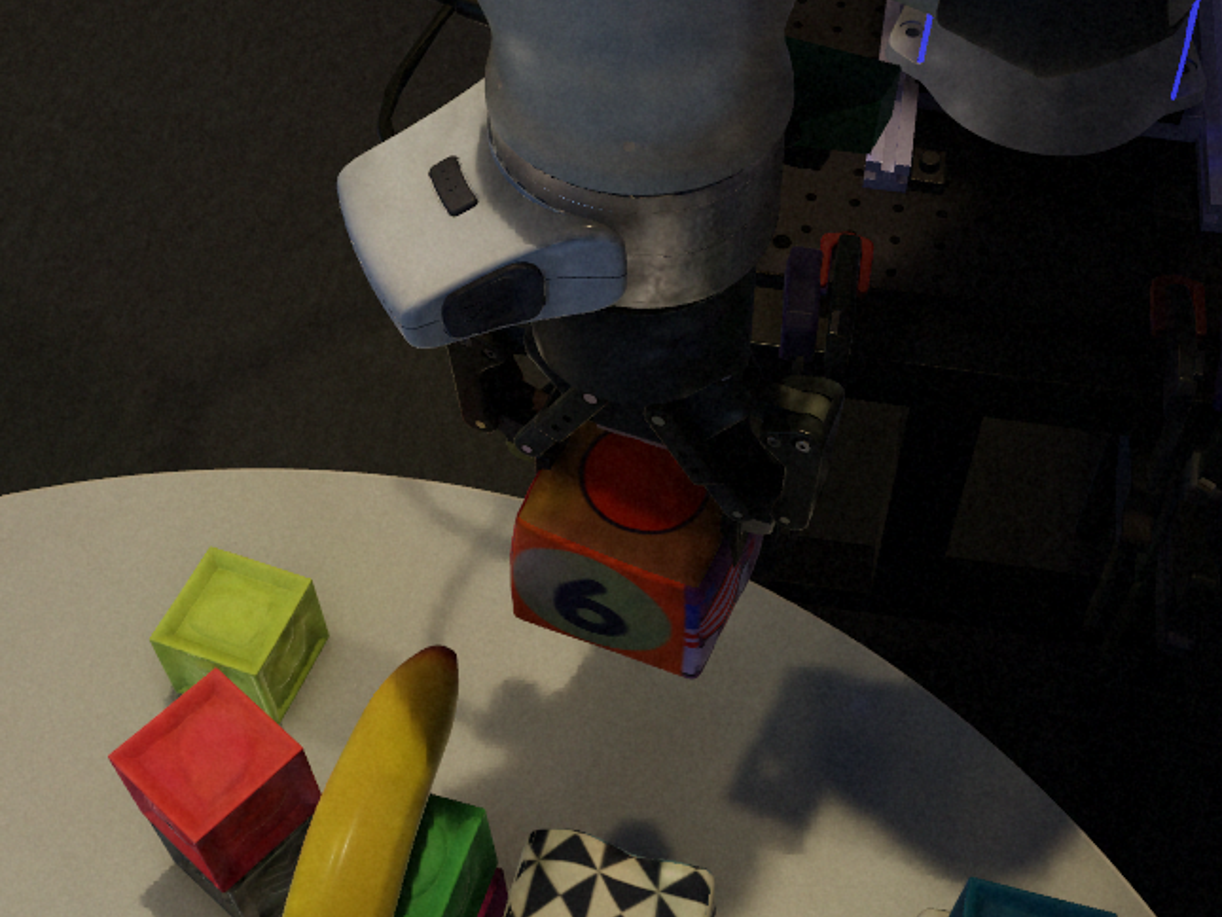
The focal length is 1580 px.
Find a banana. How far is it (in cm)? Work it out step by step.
Position in the image: (334, 900)
Endpoints: (318, 803), (416, 833)
Size in pixels = sqrt((416 - 318)^2 + (833 - 803)^2) = 102 px
True size ≈ 3.7 cm
Depth = focal length * true size / size in pixels = 1580 * 3.7 / 102 = 57.3 cm
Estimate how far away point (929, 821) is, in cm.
72.9
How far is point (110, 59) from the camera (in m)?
2.129
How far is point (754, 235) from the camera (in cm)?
46.3
